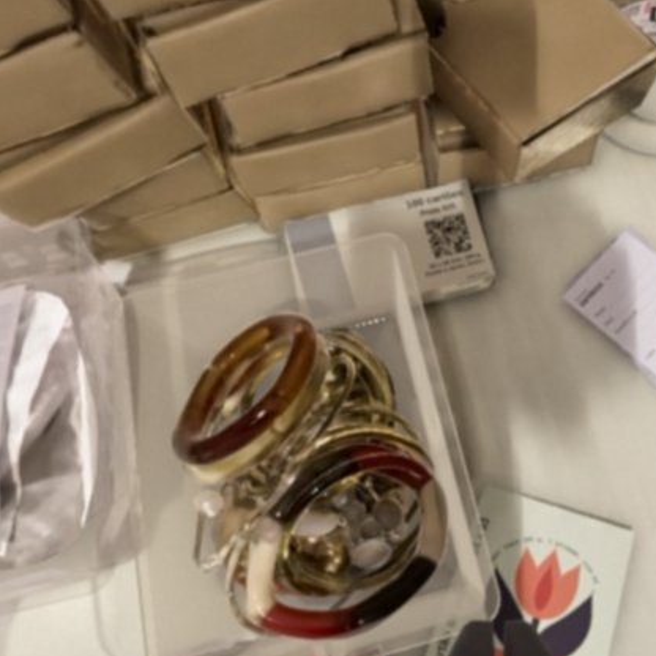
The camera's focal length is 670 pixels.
the point at (402, 554) camera range: 0.276 m.
camera depth of the point at (257, 164): 0.291 m.
deeper object, the point at (574, 136) vs the point at (297, 505): The point at (574, 136).
the point at (503, 568) depth: 0.269 m.
distance from camera to the point at (510, 565): 0.269 m.
